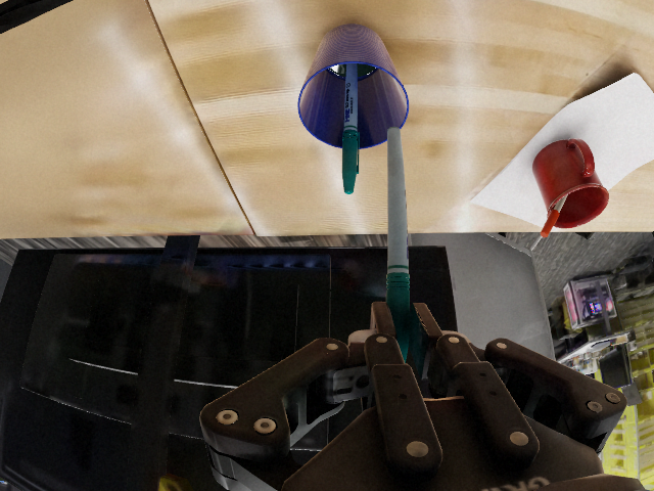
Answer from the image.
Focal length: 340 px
lens-to-marker at (393, 228) distance (millimeters) = 171
the red mug at (566, 164) depth (millimeters) = 316
range to the spot at (148, 18) (millimeters) = 238
